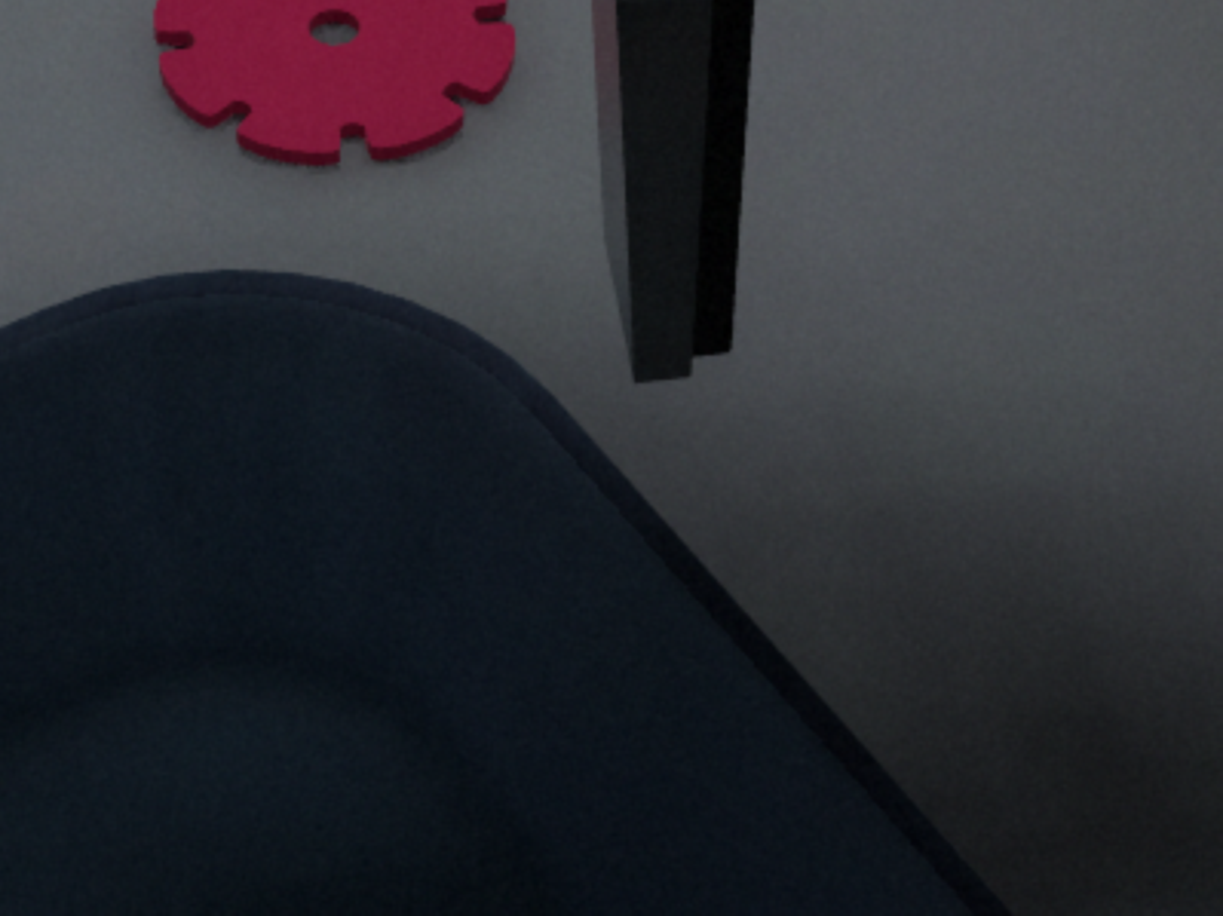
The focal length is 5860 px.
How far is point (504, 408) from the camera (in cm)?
45.7
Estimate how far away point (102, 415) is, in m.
0.467
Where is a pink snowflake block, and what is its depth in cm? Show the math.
Location: (240, 38)
Endpoints: (190, 46), (511, 24)
Span in the image = sqrt((511 - 190)^2 + (46 - 24)^2) = 322 px
Actual span: about 3.0 cm
Distance = focal length * actual span / span in the image = 5860 * 3.0 / 322 = 54.6 cm
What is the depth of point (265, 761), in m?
0.474
